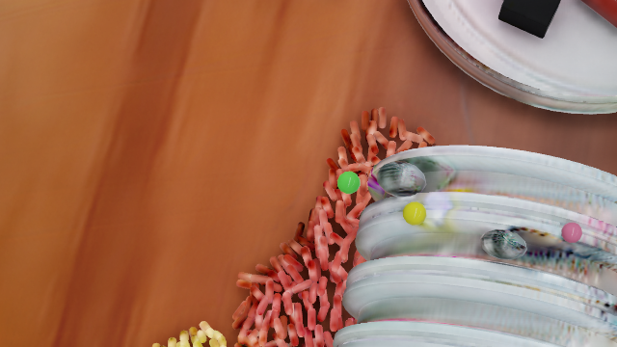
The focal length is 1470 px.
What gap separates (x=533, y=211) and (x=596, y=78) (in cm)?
21.2

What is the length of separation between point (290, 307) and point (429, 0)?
10.8 centimetres

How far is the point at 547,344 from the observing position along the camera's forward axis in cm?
23.9

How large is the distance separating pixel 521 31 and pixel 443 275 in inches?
8.73

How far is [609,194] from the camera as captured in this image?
0.252 meters

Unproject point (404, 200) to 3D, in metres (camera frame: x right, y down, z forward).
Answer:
(0.017, 0.005, 0.256)

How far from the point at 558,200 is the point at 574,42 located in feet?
0.693

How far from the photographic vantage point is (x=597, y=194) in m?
0.252

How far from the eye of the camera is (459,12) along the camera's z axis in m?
0.456

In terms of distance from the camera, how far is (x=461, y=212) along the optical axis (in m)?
0.248

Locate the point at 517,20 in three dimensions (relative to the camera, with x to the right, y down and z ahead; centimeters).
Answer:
(6.4, -4.7, 44.9)

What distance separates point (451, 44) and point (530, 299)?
0.209 m

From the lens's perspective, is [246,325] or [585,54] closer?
[246,325]

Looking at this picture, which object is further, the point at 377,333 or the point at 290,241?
the point at 290,241

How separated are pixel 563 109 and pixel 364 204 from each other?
2.67 inches

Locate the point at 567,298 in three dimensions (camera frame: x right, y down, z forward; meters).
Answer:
(0.043, 0.021, 0.242)

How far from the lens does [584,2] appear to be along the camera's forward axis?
453 millimetres

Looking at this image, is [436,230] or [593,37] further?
[593,37]

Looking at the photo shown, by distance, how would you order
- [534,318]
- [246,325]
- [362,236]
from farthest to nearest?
1. [246,325]
2. [362,236]
3. [534,318]

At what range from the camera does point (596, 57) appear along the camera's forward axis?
17.77 inches

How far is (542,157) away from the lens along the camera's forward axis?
0.249 meters

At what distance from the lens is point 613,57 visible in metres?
0.451

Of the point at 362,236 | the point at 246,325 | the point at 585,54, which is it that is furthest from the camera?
the point at 585,54
